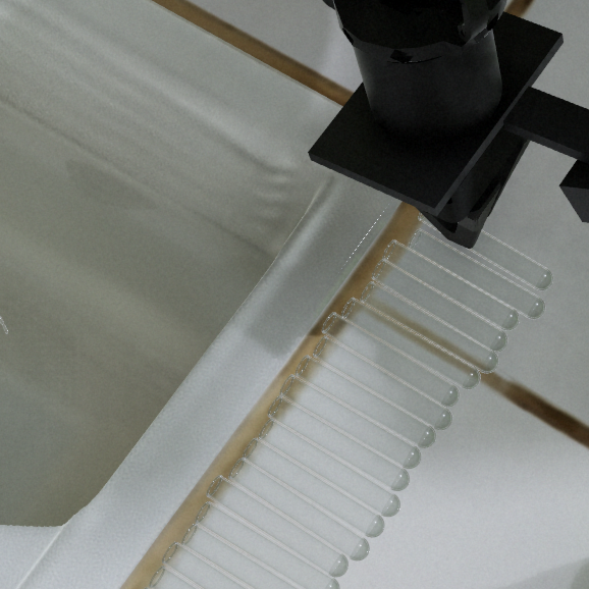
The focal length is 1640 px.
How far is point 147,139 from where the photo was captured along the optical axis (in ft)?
2.806

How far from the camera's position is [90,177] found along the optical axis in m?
0.895

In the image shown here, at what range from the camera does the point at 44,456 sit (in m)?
1.013

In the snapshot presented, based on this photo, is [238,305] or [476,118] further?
[238,305]

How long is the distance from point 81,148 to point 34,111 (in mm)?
33

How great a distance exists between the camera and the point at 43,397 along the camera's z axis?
1.030m

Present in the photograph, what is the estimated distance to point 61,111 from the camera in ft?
2.869

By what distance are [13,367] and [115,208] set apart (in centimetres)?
18.2

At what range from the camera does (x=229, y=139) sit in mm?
833

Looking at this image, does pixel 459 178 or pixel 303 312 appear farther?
pixel 303 312

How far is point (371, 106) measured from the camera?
0.694 m

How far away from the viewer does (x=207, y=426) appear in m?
0.755

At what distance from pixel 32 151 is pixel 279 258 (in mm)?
196

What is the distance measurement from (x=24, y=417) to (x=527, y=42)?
45.6 centimetres

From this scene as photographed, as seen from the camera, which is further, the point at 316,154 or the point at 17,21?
the point at 17,21

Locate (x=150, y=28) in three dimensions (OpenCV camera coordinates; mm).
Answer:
(-74, -137, 851)

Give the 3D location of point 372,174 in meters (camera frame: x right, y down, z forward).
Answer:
(0.033, -0.050, 0.686)
